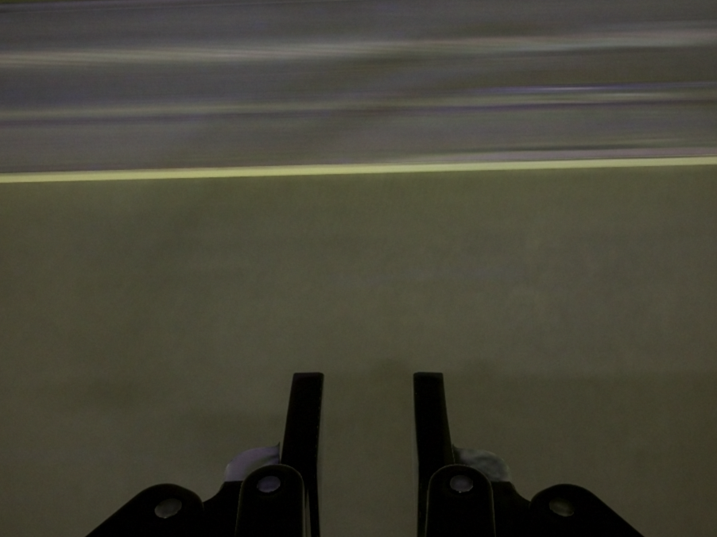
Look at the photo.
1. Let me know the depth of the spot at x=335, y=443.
27.6 cm
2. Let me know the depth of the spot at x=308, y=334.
27.6 cm
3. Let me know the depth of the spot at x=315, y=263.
27.6 cm
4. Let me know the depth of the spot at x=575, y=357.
26.9 cm
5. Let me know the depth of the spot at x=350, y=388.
27.5 cm
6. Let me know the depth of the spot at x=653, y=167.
26.5 cm
